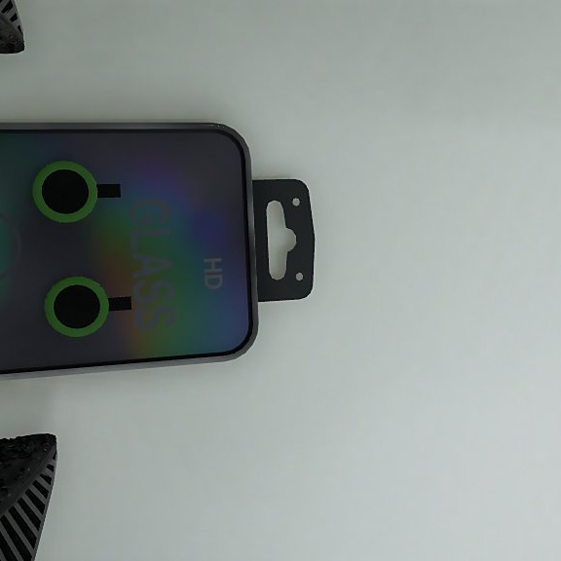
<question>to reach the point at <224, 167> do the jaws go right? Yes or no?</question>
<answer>Yes.</answer>
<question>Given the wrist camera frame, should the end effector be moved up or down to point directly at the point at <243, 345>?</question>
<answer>Down.</answer>
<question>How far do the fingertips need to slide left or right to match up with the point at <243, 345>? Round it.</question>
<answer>Right 4 cm.</answer>
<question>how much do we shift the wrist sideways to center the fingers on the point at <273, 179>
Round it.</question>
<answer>Right 4 cm.</answer>
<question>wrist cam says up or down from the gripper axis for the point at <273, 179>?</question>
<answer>Up.</answer>
